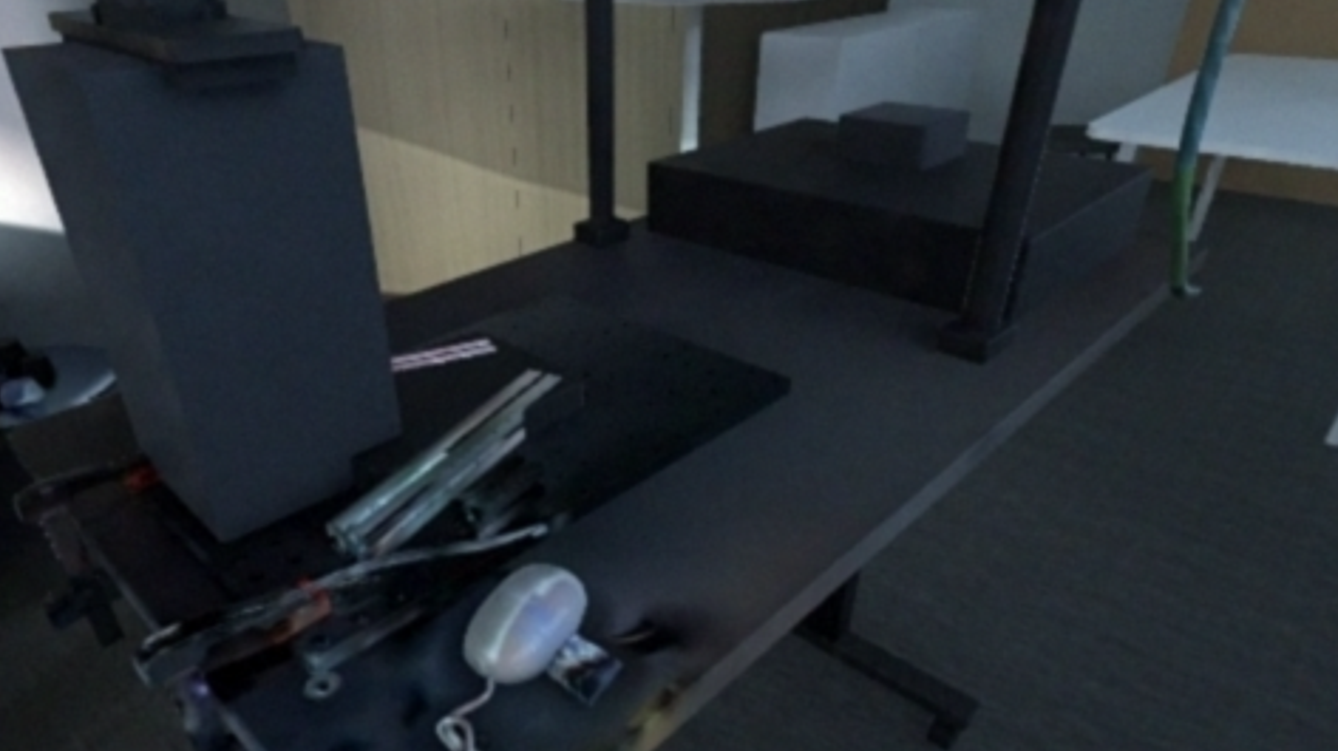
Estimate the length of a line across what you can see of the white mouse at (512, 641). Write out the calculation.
Physical size ≈ 12.1 cm
Opposite edges: (445, 745), (561, 567)
Size in pixels = √((561 − 445)² + (745 − 567)²) = 212 px
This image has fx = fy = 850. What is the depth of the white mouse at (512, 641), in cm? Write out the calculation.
Distance from the camera = focal length × physical size ÷ size in pixels = 850 × 12.1 ÷ 212 = 48.5 cm
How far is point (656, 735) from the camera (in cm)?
45.1
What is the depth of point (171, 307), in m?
0.475
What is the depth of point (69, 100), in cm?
43.0
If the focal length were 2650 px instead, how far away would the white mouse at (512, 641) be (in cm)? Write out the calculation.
Distance from the camera = focal length × physical size ÷ size in pixels = 2650 × 12.1 ÷ 212 = 151.2 cm
